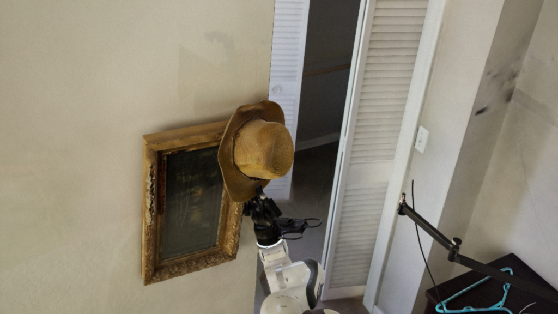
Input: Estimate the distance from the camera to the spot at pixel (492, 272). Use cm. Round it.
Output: 166 centimetres
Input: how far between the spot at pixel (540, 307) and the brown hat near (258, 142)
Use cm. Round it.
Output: 138 centimetres
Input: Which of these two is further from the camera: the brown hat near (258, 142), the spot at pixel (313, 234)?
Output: the spot at pixel (313, 234)
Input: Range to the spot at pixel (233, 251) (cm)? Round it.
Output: 189 centimetres
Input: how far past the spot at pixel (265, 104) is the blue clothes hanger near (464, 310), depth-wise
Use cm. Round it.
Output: 52 centimetres
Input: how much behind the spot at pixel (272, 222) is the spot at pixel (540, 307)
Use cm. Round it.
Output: 50 centimetres
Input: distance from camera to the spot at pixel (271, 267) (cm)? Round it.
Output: 176 centimetres
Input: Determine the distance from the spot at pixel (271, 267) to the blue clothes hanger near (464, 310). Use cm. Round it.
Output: 86 centimetres
